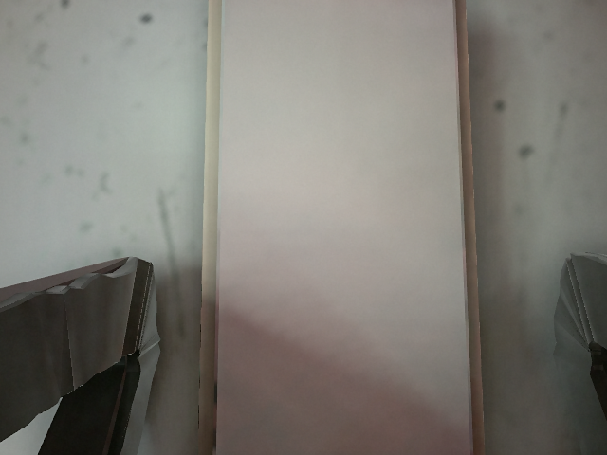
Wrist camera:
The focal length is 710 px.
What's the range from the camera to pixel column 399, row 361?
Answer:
2.9 in
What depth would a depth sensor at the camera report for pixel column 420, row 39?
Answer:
3.2 in
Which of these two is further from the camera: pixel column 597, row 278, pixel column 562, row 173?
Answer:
pixel column 562, row 173
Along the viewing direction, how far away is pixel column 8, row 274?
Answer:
4.0 in
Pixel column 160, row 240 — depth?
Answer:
4.0 in
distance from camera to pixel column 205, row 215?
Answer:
3.3 in
